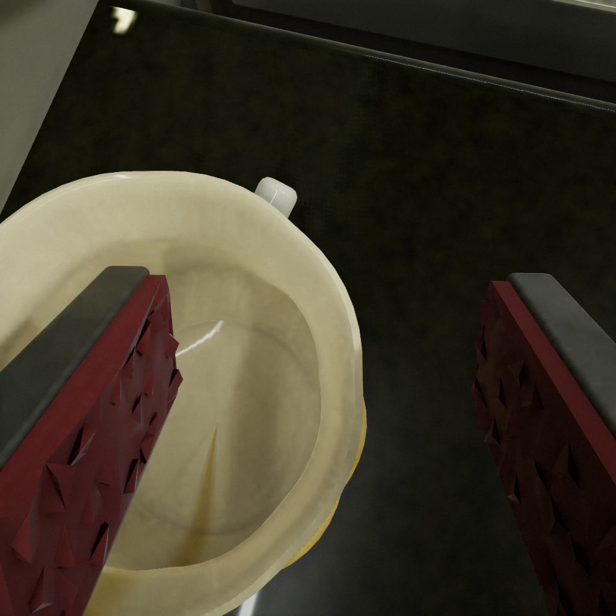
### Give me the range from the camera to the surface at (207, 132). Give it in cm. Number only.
16.7

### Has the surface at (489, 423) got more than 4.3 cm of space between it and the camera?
Yes

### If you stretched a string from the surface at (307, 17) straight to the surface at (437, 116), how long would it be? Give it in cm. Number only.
9.5

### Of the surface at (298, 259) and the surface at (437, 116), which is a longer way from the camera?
surface at (437, 116)

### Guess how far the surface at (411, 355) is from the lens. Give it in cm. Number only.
14.7

